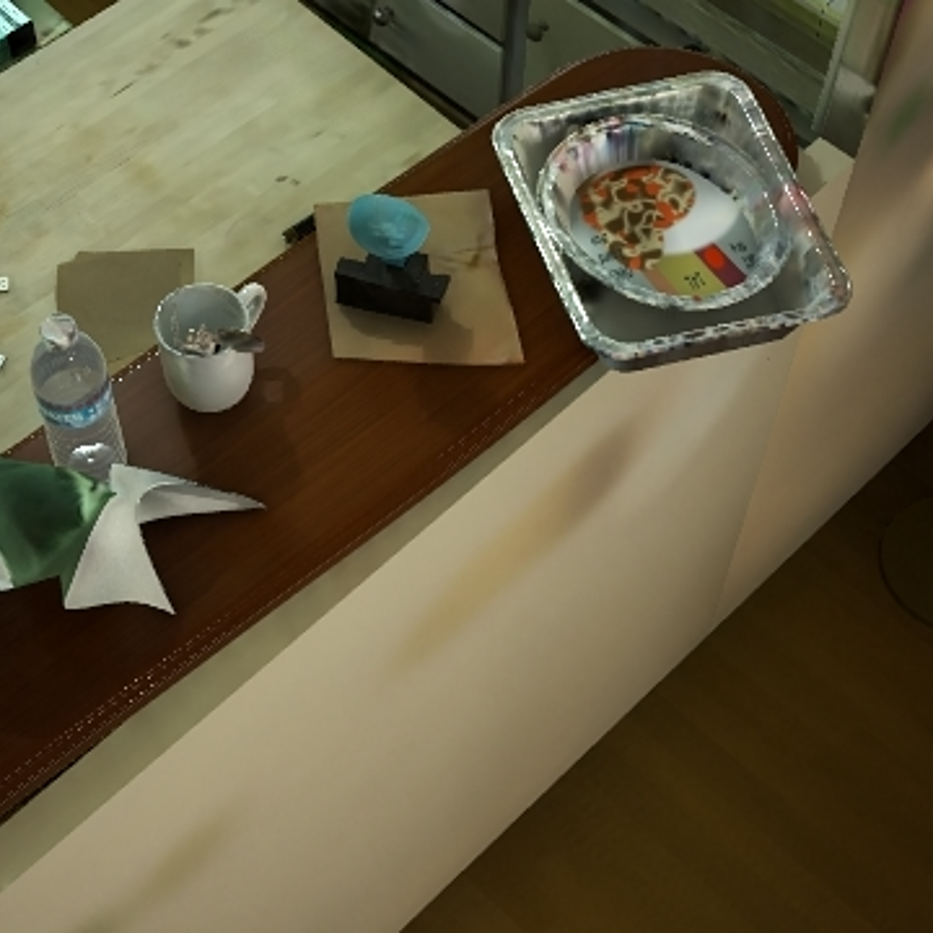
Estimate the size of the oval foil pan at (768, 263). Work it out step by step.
Actual size ~ 24.3 cm
Edges: (552, 155), (781, 269)
Size in the image = sqrt((781 - 552)**2 + (269 - 155)**2) = 256 px
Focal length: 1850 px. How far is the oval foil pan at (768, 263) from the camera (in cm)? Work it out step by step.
Distance from the camera = focal length * actual size / size in the image = 1850 * 24.3 / 256 = 175.6 cm
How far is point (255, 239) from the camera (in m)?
1.991
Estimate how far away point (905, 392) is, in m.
2.694
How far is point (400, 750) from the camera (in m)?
2.020
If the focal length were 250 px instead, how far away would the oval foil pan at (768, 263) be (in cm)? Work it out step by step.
Distance from the camera = focal length * actual size / size in the image = 250 * 24.3 / 256 = 23.7 cm
